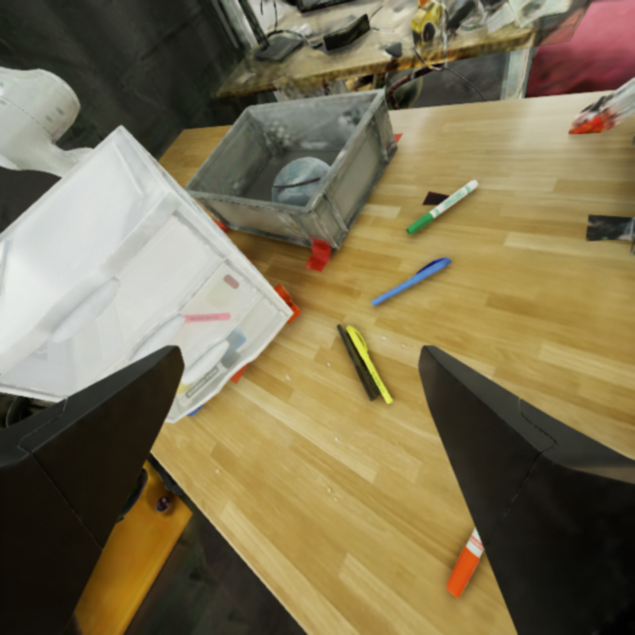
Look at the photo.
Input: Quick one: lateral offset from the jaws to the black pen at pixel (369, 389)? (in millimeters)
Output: right by 80
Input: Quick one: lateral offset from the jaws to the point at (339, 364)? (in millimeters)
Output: right by 41
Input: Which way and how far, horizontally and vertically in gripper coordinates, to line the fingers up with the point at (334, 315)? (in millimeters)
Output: right by 36, down by 178
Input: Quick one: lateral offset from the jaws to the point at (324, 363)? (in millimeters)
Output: right by 18
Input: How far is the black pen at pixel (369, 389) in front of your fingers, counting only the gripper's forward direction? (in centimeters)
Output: 22.4
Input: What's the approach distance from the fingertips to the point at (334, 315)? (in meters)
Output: 0.358
